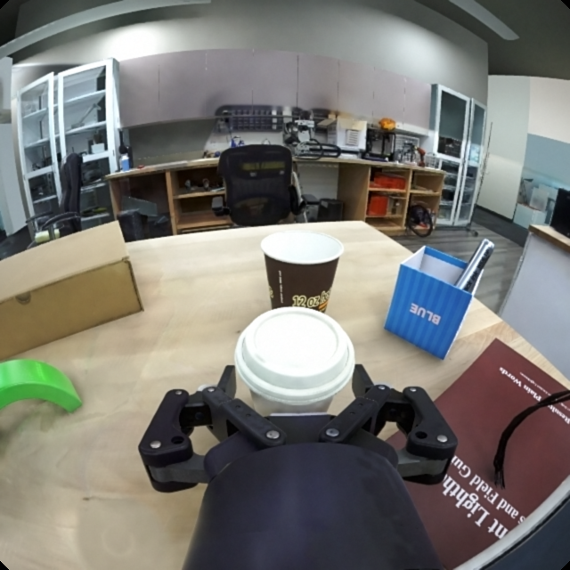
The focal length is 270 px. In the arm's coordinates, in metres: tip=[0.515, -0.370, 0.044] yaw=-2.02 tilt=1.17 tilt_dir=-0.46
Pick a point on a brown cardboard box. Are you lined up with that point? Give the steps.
Brown cardboard box: at (106, 289)
Going straight down, the gripper lands at: (292, 405)
Gap right in the picture ≈ -0.242 m
Gap up in the picture ≈ 0.121 m
Picture right, in the arm's axes = (cos(yaw), sin(yaw)) = (cos(-2.02), sin(-2.02)) = (-0.434, -0.901)
Picture up, in the arm's axes = (-sin(yaw), cos(yaw)) = (0.901, -0.434)
Move = gap right × picture right + gap up × picture up = -0.242 × (-0.434, -0.901) + 0.121 × (0.901, -0.434) = (0.214, 0.166) m
Target = tip + move = (0.515, -0.370) + (0.214, 0.166) = (0.729, -0.204) m
Distance to move = √(0.214² + 0.166²) = 0.271 m
Lined up (within 0.02 m)? 0.271 ≥ 0.02, so no
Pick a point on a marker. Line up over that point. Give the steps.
Marker: at (471, 272)
Going straight down, the gripper lands at: (292, 405)
Gap right in the picture ≈ 0.221 m
Gap up in the picture ≈ 0.106 m
Picture right, in the arm's axes = (cos(yaw), sin(yaw)) = (cos(-2.02), sin(-2.02)) = (-0.434, -0.901)
Picture up, in the arm's axes = (-sin(yaw), cos(yaw)) = (0.901, -0.434)
Move = gap right × picture right + gap up × picture up = 0.221 × (-0.434, -0.901) + 0.106 × (0.901, -0.434) = (0.000, -0.245) m
Target = tip + move = (0.515, -0.370) + (0.000, -0.245) = (0.515, -0.615) m
Distance to move = √(0.000² + (-0.245)²) = 0.245 m
Lined up before the move (within 0.02 m)? 0.245 ≥ 0.02, so no
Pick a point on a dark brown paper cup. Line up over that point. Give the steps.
Dark brown paper cup: at (310, 283)
Going straight down, the gripper lands at: (292, 405)
Gap right in the picture ≈ 0.017 m
Gap up in the picture ≈ 0.091 m
Picture right, in the arm's axes = (cos(yaw), sin(yaw)) = (cos(-2.02), sin(-2.02)) = (-0.434, -0.901)
Picture up, in the arm's axes = (-sin(yaw), cos(yaw)) = (0.901, -0.434)
Move = gap right × picture right + gap up × picture up = 0.017 × (-0.434, -0.901) + 0.091 × (0.901, -0.434) = (0.075, -0.055) m
Target = tip + move = (0.515, -0.370) + (0.075, -0.055) = (0.590, -0.425) m
Distance to move = √(0.075² + (-0.055)²) = 0.093 m
Lined up before the move (within 0.02 m)? 0.093 ≥ 0.02, so no
